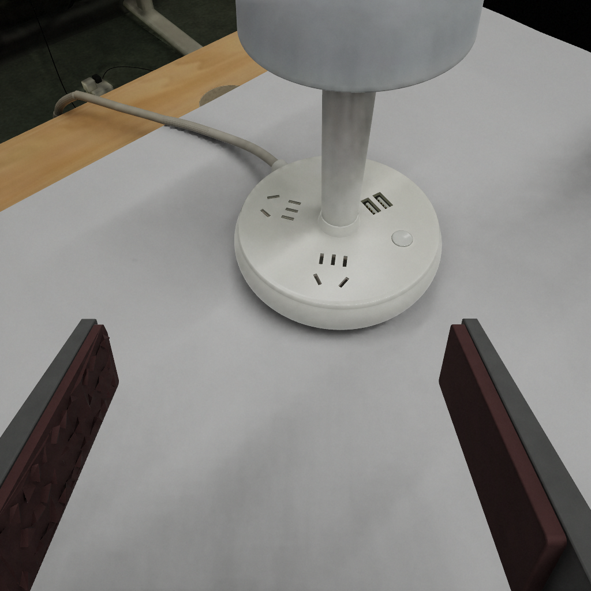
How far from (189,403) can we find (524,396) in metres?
0.17

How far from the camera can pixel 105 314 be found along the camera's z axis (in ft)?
0.91

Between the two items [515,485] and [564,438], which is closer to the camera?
[515,485]

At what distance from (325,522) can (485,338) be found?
14.3cm

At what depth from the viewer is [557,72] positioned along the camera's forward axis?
40.7 cm

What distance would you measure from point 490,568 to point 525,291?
150 mm

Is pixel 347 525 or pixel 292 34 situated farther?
pixel 347 525

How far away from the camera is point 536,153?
13.82 inches

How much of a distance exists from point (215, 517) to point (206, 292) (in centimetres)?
12.3

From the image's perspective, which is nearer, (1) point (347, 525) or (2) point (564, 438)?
(1) point (347, 525)

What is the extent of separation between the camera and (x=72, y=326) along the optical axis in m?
0.27

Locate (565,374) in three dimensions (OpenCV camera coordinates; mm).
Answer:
(141, 41, 255)

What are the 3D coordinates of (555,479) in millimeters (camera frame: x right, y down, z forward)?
(43, 30, 80)

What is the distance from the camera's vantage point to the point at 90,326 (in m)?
0.12

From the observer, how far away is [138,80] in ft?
1.46

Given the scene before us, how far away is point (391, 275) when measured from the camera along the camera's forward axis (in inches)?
10.03

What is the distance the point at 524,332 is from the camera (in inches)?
10.59
